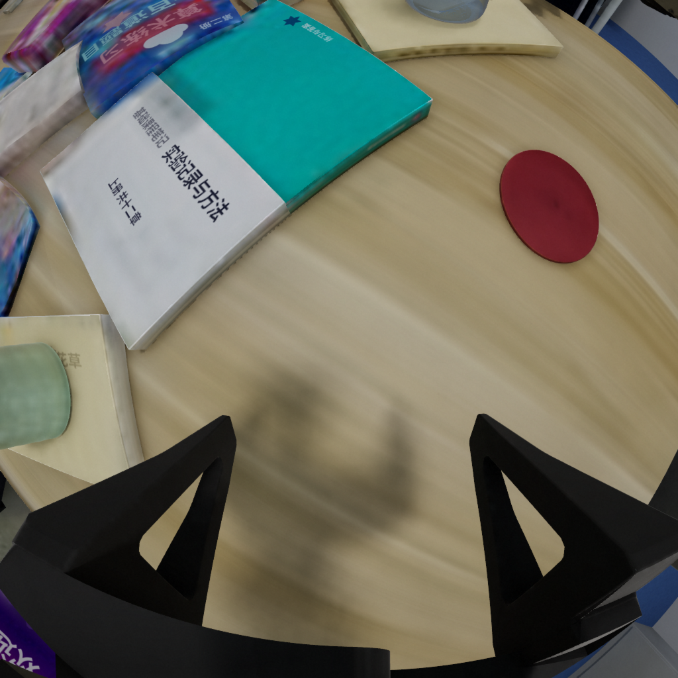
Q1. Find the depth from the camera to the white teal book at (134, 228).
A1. About 19.8 cm.

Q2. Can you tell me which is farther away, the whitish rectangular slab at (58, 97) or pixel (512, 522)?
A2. The whitish rectangular slab at (58, 97).

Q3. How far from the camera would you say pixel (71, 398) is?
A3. About 19.9 cm.

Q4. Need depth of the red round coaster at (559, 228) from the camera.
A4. About 19.8 cm.

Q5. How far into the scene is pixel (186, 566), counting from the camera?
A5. About 7.9 cm.

